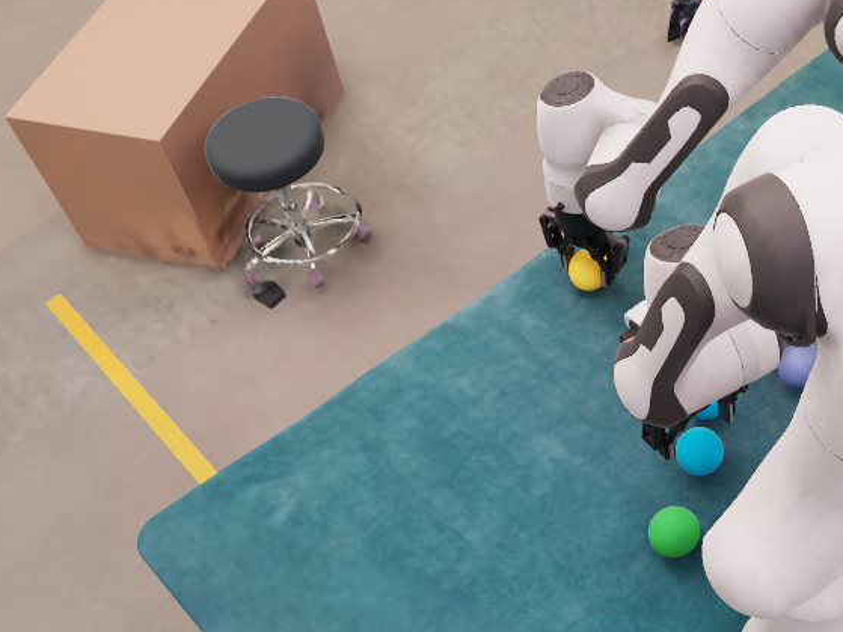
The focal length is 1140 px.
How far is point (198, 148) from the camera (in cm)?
261.4
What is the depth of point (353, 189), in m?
2.941
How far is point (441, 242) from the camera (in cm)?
279.8
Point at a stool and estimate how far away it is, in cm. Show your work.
Pixel: (272, 141)
Opposite edges: (259, 98), (317, 287)
Apparent span = sqrt((317 - 259)^2 + (287 - 98)^2) = 198 px
Actual span: about 44.8 cm
Depth = focal length * actual span / apparent span = 1140 * 44.8 / 198 = 257.9 cm
